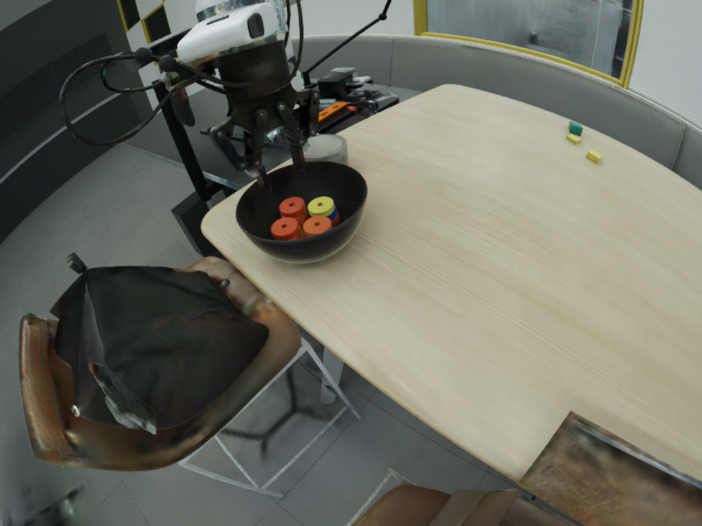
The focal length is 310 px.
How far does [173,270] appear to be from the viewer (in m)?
0.661

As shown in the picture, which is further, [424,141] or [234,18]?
[424,141]

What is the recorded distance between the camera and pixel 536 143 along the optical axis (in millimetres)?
559

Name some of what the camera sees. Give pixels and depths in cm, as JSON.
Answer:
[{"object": "bag", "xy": [132, 315], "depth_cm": 46.3}, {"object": "brown seat", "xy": [49, 430], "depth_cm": 26.2}, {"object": "yellow ring", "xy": [322, 206], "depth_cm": 40.4}, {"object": "red ring", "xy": [295, 209], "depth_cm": 40.7}]

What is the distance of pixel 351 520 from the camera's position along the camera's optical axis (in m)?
0.718

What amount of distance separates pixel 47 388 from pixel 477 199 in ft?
2.739

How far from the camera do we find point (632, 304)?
0.921 feet

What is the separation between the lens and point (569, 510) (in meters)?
0.152

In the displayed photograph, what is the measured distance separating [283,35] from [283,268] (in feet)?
1.996

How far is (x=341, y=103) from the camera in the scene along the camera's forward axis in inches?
31.04

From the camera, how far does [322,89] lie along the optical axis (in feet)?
2.891

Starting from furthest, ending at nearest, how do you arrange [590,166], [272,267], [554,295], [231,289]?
[231,289] → [590,166] → [272,267] → [554,295]

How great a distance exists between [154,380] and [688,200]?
1.200 m

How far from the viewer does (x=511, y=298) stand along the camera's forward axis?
319 millimetres

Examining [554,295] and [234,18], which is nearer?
[234,18]

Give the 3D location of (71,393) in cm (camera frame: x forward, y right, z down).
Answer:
(38.1, -54.8, 25.6)

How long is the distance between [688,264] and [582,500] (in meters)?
0.473

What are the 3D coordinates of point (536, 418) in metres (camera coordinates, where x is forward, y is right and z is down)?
(0.226, 0.175, 0.147)
